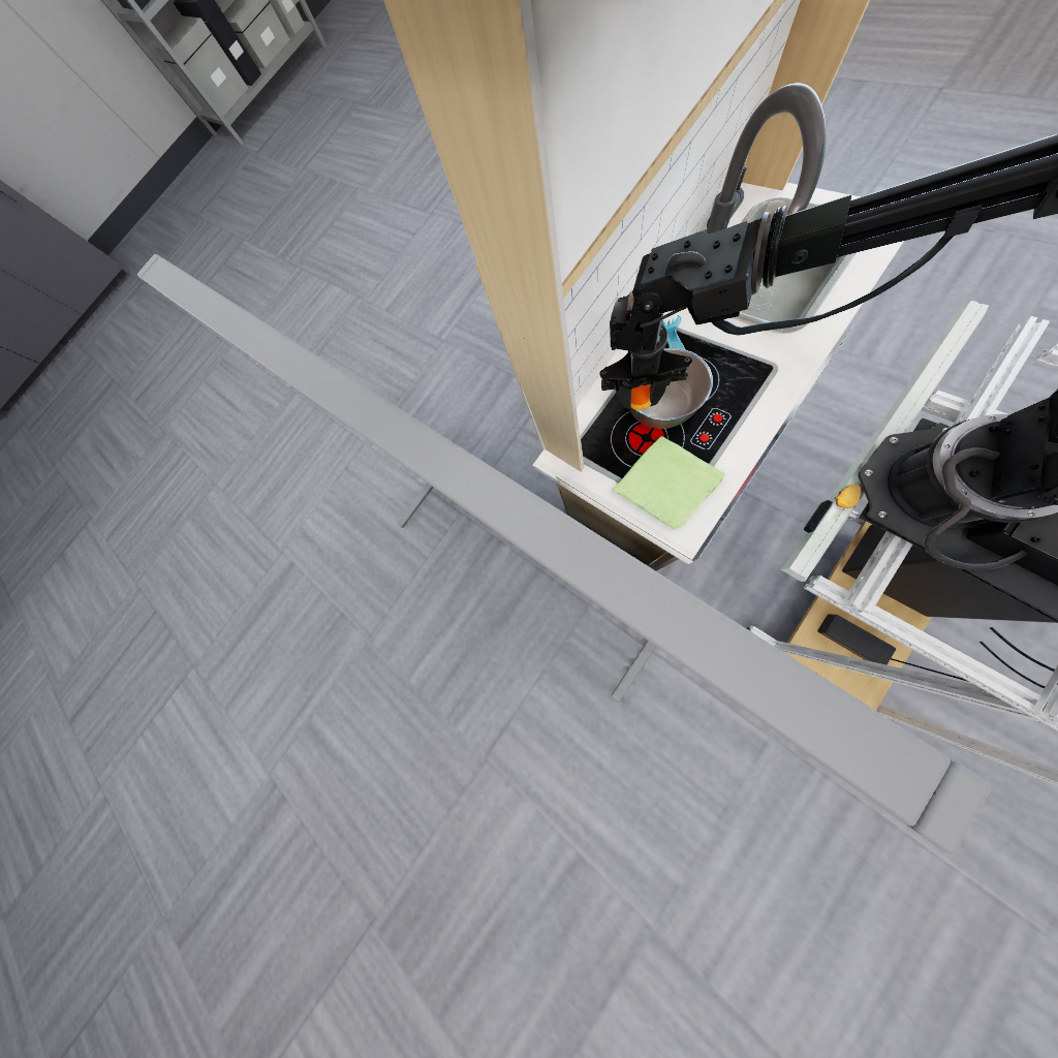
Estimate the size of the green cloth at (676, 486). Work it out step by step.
Actual size ≈ 10.8 cm
Endpoints: (636, 461), (701, 503)
Size in the image = √((701 - 636)² + (503 - 461)²) = 77 px
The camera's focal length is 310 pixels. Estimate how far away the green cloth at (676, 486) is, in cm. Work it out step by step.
Distance from the camera = focal length × actual size / size in the image = 310 × 10.8 / 77 = 43.5 cm
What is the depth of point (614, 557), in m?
0.230
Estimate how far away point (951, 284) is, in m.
1.045
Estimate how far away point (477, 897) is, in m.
0.941
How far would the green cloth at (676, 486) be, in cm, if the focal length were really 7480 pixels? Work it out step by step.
Distance from the camera = focal length × actual size / size in the image = 7480 × 10.8 / 77 = 1049.1 cm
